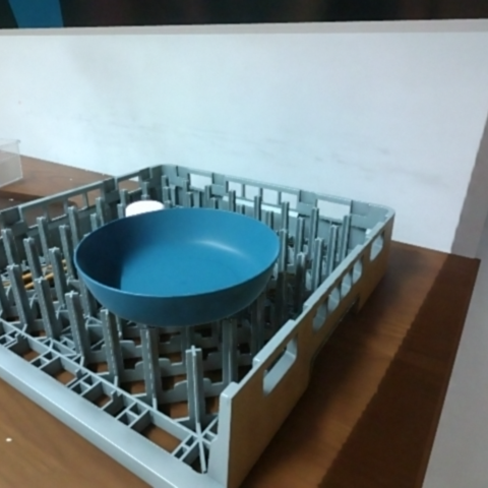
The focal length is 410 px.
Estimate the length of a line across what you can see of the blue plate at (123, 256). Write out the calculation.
True span ≈ 18.9 cm
Opposite edges: (76, 267), (274, 267)
Span in the image = 274 − 76 = 198 px
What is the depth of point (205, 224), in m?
0.507
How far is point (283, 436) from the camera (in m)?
0.381
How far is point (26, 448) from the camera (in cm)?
36.7
